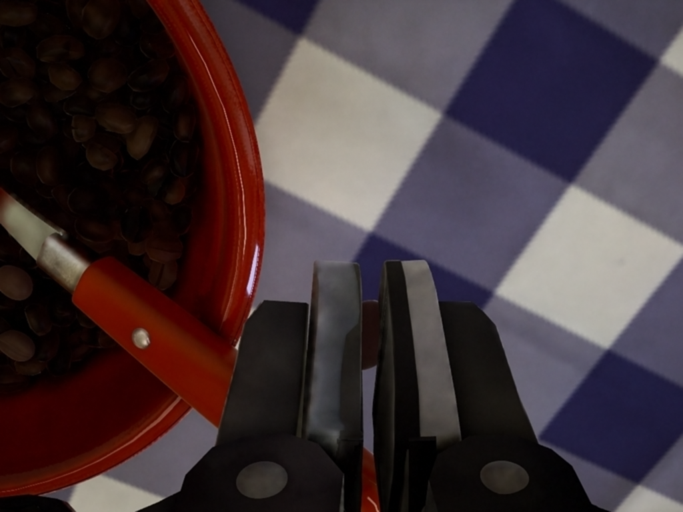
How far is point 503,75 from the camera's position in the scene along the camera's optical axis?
205mm

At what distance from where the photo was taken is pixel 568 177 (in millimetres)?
218

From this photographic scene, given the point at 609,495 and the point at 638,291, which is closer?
the point at 638,291

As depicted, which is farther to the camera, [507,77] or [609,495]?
[609,495]

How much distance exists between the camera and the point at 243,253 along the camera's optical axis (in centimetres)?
16.4

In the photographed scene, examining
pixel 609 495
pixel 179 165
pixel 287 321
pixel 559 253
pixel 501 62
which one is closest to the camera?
pixel 287 321

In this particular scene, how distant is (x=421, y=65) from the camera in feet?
0.668

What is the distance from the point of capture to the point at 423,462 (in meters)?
0.067

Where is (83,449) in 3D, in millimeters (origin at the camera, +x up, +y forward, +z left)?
(-48, 189, 64)

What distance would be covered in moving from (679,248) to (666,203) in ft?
0.053

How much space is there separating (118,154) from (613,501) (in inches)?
8.04

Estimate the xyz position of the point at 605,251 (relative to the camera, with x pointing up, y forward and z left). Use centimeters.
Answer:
(0.1, 22.8, -7.9)

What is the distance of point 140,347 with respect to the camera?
16.9 cm

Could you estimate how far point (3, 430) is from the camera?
0.667ft

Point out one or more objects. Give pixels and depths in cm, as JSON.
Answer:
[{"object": "bean", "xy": [16, 282], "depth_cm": 18.8}, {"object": "red-handled spoon", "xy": [195, 373], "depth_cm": 16.6}]

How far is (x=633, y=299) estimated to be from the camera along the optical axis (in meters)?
0.236

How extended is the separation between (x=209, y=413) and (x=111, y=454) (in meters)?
0.036

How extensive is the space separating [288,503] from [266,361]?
27 mm
